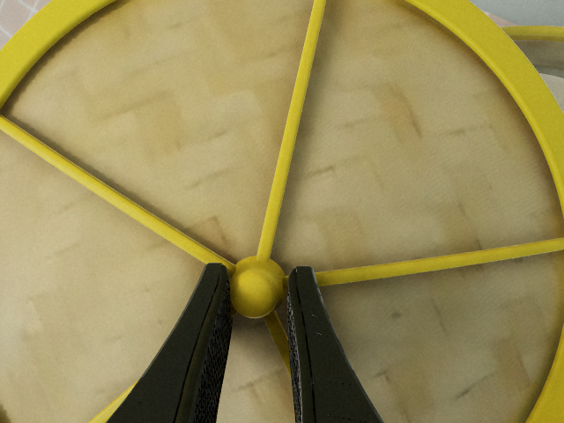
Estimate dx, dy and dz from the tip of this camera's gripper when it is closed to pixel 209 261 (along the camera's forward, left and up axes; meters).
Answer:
(0.002, 0.015, 0.007)

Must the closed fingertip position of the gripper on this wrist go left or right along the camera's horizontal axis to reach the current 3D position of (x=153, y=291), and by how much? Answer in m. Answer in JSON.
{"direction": "left", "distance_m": 0.034}

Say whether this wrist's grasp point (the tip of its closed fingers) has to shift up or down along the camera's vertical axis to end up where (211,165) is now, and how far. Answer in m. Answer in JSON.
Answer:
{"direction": "up", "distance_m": 0.037}

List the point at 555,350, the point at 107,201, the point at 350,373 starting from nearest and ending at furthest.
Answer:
the point at 350,373 → the point at 107,201 → the point at 555,350

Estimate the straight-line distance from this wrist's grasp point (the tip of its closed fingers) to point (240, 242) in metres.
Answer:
0.014

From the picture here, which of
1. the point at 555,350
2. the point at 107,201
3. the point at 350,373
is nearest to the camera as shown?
the point at 350,373

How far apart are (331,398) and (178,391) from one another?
1.21 inches

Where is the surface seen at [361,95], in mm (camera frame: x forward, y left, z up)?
(132, -28, 40)

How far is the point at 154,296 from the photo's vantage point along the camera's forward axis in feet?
0.407

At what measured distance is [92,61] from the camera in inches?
5.47

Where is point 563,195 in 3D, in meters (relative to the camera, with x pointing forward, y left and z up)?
(0.139, -0.102, 0.006)

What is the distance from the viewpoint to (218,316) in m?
0.099

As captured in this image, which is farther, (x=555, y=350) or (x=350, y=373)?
(x=555, y=350)

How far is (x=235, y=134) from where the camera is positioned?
0.126 m

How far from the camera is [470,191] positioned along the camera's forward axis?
0.134m

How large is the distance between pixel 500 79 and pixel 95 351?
0.172 meters

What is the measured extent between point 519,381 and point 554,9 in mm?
222

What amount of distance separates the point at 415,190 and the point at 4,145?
149 mm

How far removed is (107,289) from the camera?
0.418ft

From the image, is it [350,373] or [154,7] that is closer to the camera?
[350,373]

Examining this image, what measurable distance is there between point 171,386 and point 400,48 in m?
0.131

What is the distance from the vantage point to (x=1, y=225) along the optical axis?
0.139 m

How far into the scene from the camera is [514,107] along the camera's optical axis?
0.143m

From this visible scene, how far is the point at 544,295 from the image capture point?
0.143 meters

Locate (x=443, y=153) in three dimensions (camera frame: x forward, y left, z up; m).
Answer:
(0.133, -0.056, 0.020)

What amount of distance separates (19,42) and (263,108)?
3.71 inches

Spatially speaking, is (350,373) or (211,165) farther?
(211,165)
